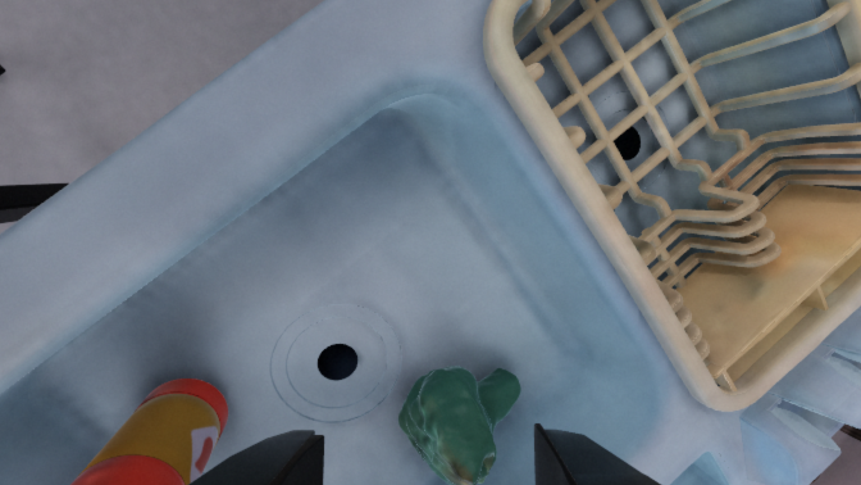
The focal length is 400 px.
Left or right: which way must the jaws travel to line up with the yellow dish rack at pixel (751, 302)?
right
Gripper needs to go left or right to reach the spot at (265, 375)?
left
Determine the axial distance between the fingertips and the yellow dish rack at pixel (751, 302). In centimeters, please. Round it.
7 cm
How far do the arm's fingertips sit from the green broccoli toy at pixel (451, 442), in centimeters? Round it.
6 cm
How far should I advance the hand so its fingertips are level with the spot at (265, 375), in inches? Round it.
3 in
